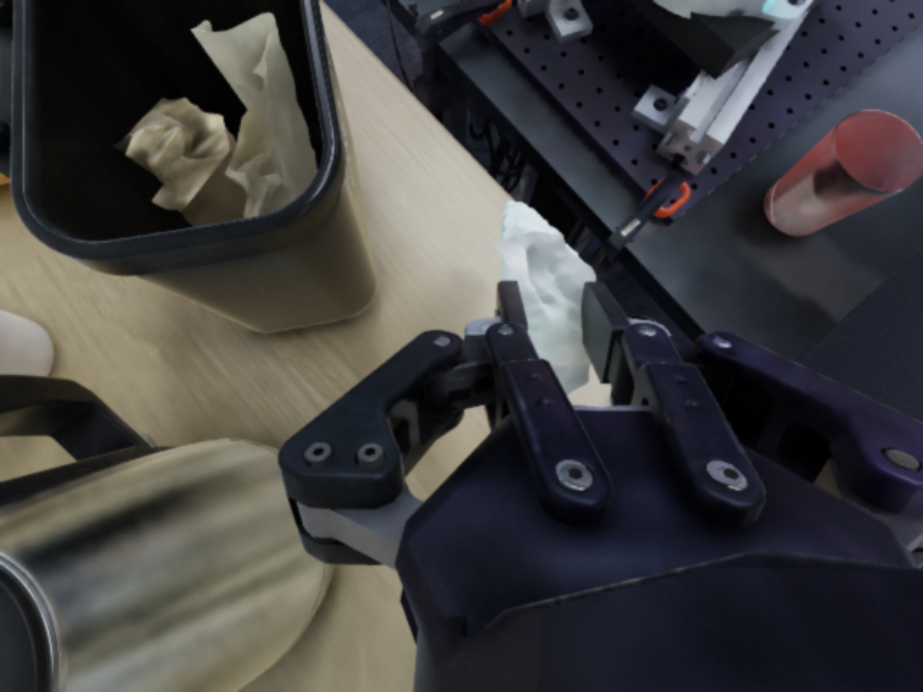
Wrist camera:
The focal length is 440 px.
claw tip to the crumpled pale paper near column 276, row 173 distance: 0.143 meters
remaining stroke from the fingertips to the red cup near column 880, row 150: 0.227 meters
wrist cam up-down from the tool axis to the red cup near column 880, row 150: Up: 0.027 meters
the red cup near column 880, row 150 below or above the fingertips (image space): Above
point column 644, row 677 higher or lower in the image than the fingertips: Lower
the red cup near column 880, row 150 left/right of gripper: Right
